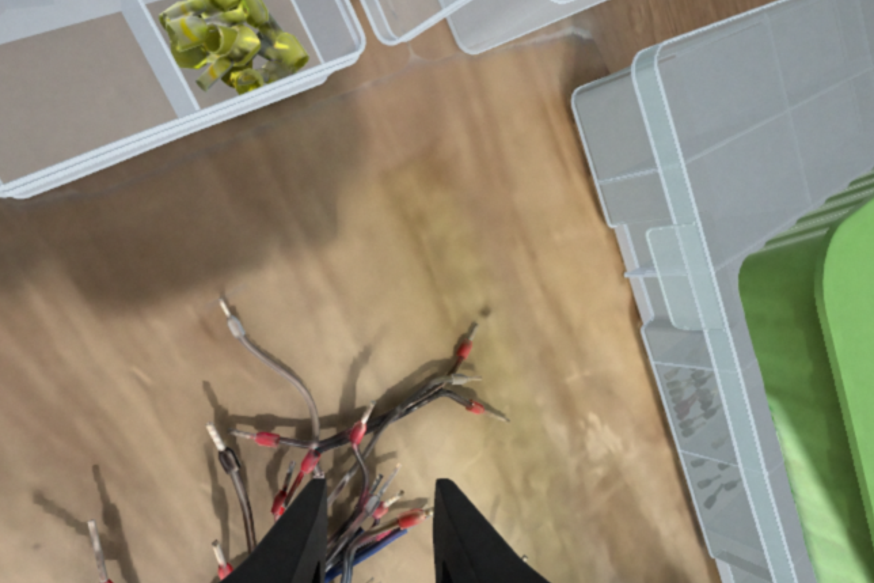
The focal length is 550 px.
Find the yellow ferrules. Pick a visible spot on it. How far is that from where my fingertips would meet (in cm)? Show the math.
Where the fingertips would meet: pixel (380, 503), depth: about 11.1 cm
Yellow ferrules: pixel (190, 16), depth: about 14.2 cm
Ahead = object depth - fingertip depth = 14.2 - 11.1 = 3.1 cm
Right of the fingertips: about -5.0 cm
Down from the fingertips: about -11.4 cm
Total distance = sqrt(ahead^2 + right^2 + down^2) = sqrt(3.1^2 + (-5.0)^2 + (-11.4)^2) = 12.8 cm
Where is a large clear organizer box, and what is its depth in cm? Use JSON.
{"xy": [829, 60], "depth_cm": 23.0}
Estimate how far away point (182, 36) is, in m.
0.140
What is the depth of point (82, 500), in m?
0.148
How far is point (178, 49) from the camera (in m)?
0.145
